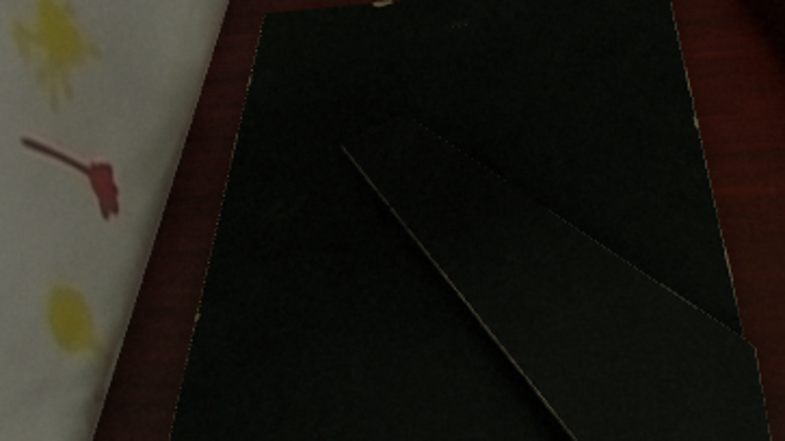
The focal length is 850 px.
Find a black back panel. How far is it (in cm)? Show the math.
Pixel: (442, 195)
Edge pixels: (211, 243), (726, 252)
Size in pixels = sqrt((726 - 211)**2 + (252 - 243)**2) = 515 px
True size ~ 20.3 cm
Distance from the camera = focal length * true size / size in pixels = 850 * 20.3 / 515 = 33.5 cm
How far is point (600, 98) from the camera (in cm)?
37.3
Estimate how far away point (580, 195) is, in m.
0.342
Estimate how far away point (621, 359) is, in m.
0.284
